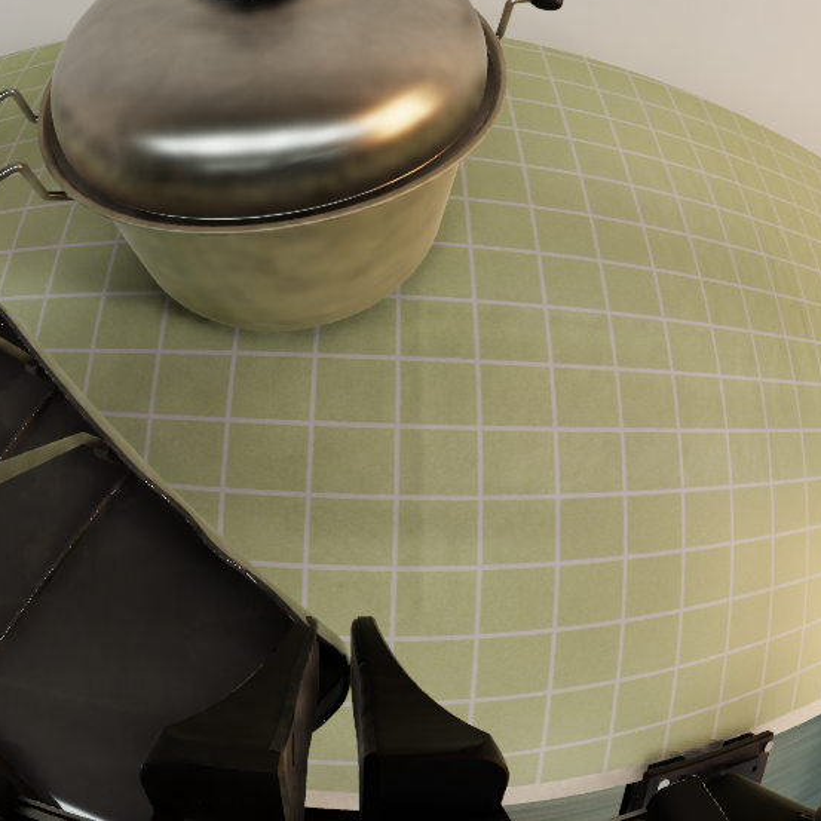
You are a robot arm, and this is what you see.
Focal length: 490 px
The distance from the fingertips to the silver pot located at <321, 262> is 5.9 inches.
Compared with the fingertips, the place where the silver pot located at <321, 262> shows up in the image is higher.
